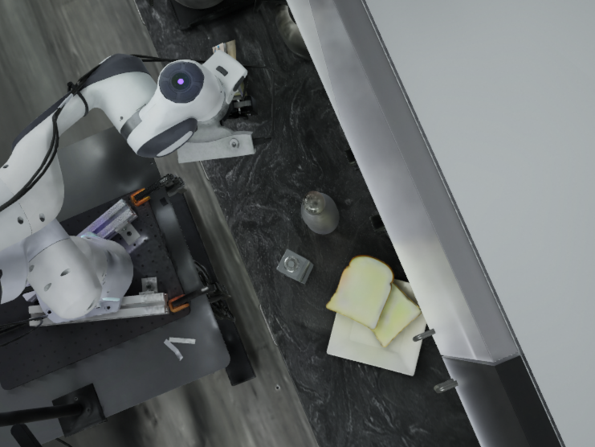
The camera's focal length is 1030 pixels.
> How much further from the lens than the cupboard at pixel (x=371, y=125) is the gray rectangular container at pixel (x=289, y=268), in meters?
approximately 1.07 m
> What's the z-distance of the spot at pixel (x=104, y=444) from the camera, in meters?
approximately 3.01 m
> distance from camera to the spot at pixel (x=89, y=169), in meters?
approximately 2.34 m
